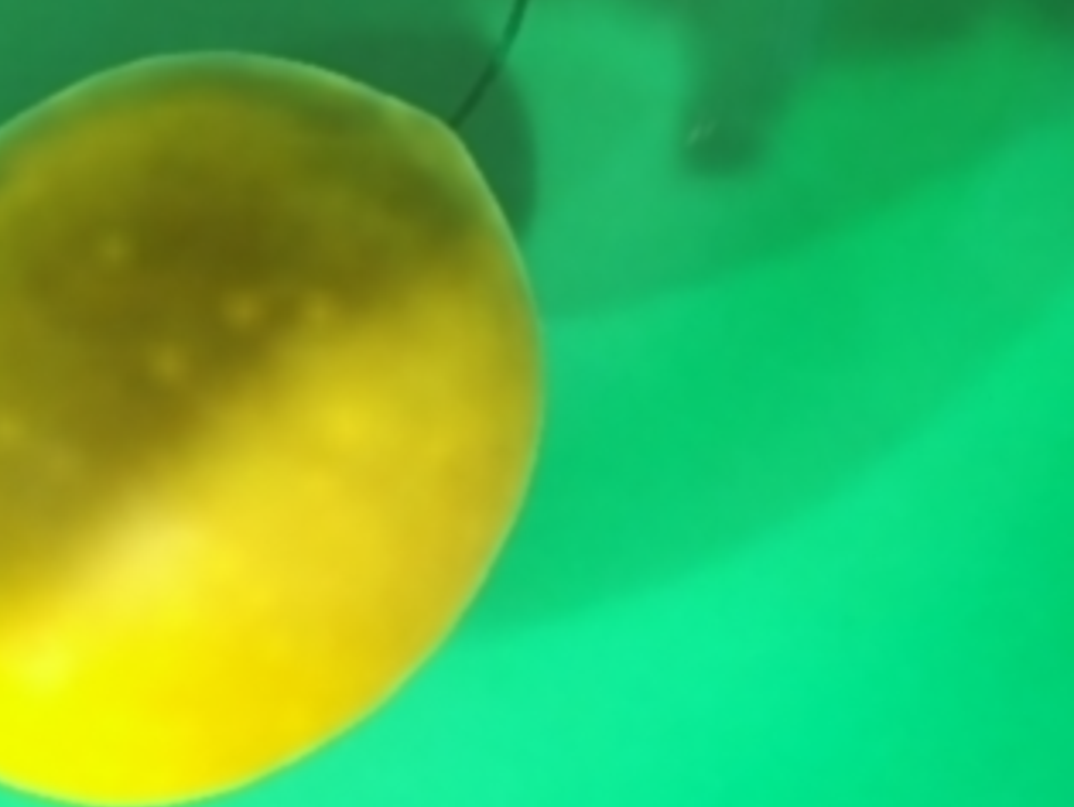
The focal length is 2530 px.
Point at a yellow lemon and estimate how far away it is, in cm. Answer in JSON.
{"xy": [230, 456], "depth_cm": 17.2}
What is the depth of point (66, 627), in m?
0.175
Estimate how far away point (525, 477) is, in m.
0.190
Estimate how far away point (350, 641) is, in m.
0.180
